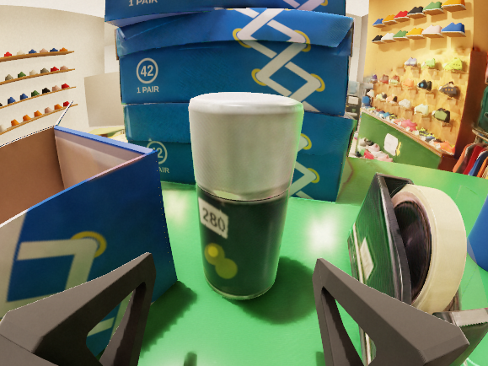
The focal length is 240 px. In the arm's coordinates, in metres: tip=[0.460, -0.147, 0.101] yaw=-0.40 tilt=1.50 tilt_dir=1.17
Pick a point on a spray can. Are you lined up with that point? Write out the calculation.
Spray can: pixel (249, 248)
Where the gripper would land if lowered straight down: (233, 338)
Offset right in the image ≈ 0.009 m
Offset up in the image ≈ 0.035 m
Image right, in the arm's axes = (cos(yaw), sin(yaw)) = (cos(-0.40), sin(-0.40)) = (0.921, -0.389)
Image up, in the arm's axes = (-sin(yaw), cos(yaw)) = (0.389, 0.921)
Move = offset right · image right + offset up · image up = 0.009 · (0.921, -0.389) + 0.035 · (0.389, 0.921) = (0.022, 0.029) m
New position = tip + move = (0.460, -0.147) + (0.022, 0.029) = (0.482, -0.118) m
Length of the move = √(0.022² + 0.029²) = 0.036 m
Lined up (within 0.02 m)? 0.036 ≥ 0.02, so no
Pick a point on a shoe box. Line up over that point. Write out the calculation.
Shoe box: pixel (324, 46)
Where the gripper would land if lowered straight down: (233, 338)
Offset right in the image ≈ 0.092 m
Offset up in the image ≈ 0.203 m
Image right, in the arm's axes = (cos(yaw), sin(yaw)) = (cos(-0.40), sin(-0.40)) = (0.921, -0.389)
Image up, in the arm's axes = (-sin(yaw), cos(yaw)) = (0.389, 0.921)
Move = offset right · image right + offset up · image up = 0.092 · (0.921, -0.389) + 0.203 · (0.389, 0.921) = (0.164, 0.151) m
New position = tip + move = (0.460, -0.147) + (0.164, 0.151) = (0.624, 0.004) m
Length of the move = √(0.164² + 0.151²) = 0.223 m
Lined up before moving (within 0.02 m)? 0.223 ≥ 0.02, so no
